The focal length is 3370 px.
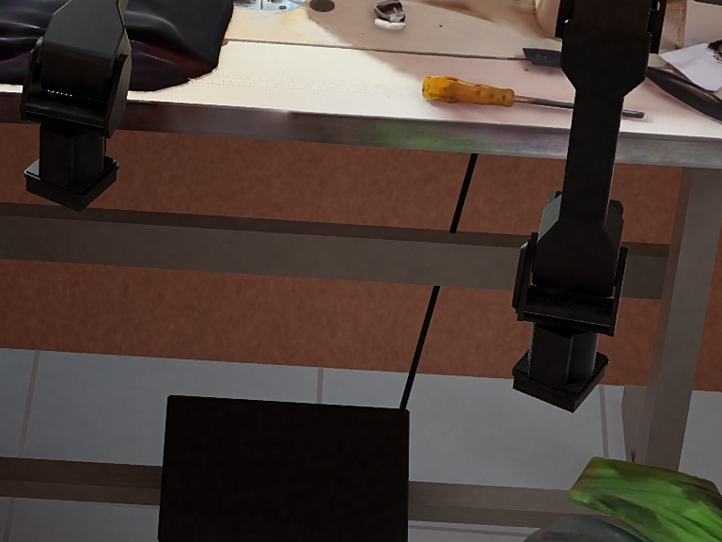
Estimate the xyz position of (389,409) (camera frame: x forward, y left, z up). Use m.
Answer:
(3.886, -0.033, -0.160)

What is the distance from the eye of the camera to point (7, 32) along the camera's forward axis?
10.580 ft

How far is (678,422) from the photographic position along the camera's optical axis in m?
3.820

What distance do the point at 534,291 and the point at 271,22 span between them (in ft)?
1.874

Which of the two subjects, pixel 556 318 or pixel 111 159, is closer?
pixel 556 318

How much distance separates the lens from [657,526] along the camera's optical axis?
3490mm

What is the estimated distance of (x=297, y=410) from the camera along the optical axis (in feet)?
12.715

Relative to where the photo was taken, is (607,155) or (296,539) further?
(296,539)

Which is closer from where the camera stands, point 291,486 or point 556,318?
point 556,318

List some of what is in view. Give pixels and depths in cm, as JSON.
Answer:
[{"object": "white paper scrap", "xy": [682, 60], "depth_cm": 331.3}, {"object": "black strip", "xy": [656, 75], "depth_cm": 327.5}, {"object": "yellow handled screwdriver", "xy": [455, 88], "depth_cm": 321.8}, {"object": "green cloth", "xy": [693, 509], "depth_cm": 351.1}]

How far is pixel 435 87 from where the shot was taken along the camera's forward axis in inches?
126.69

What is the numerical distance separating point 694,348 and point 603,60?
1145 millimetres

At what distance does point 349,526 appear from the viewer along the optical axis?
3780 millimetres

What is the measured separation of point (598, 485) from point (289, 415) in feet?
1.615

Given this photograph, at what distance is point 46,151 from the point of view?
3.027 metres

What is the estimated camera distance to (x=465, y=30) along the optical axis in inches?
131.17

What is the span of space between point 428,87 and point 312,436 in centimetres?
74.2

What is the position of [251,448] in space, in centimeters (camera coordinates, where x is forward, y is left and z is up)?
(383.8, 12.5, -20.2)
